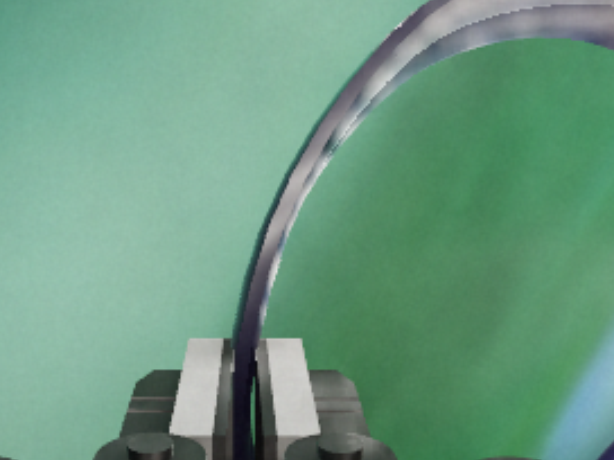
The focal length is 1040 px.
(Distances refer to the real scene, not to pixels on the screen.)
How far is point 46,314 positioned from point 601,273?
0.177m

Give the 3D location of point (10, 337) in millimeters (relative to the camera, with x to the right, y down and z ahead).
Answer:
(-68, 25, 238)

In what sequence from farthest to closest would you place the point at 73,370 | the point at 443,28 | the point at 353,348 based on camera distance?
the point at 353,348 > the point at 73,370 > the point at 443,28

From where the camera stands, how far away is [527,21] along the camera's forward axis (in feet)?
0.622

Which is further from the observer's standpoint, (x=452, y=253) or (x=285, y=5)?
(x=452, y=253)

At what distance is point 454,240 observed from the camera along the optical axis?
0.300 meters

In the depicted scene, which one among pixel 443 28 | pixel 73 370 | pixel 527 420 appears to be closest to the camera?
pixel 443 28

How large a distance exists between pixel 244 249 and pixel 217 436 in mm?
148

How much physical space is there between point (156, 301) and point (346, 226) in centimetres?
5.7

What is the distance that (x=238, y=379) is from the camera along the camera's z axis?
5.79 inches

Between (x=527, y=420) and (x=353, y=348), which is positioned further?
(x=527, y=420)

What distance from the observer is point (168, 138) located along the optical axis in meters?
0.253

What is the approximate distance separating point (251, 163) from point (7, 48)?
0.222 ft

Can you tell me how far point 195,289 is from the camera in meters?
0.261

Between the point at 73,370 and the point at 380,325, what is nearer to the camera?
the point at 73,370

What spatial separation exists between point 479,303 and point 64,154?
0.132 m

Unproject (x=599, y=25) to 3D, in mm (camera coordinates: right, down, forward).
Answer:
(57, -40, 206)

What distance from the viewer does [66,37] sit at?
0.780ft

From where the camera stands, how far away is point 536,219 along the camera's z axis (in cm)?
31.5

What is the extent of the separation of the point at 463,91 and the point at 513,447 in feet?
0.357

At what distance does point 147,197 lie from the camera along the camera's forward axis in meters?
0.252

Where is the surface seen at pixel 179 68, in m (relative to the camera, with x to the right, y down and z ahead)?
(-0.031, -0.039, 0.253)

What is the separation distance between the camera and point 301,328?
0.277 meters
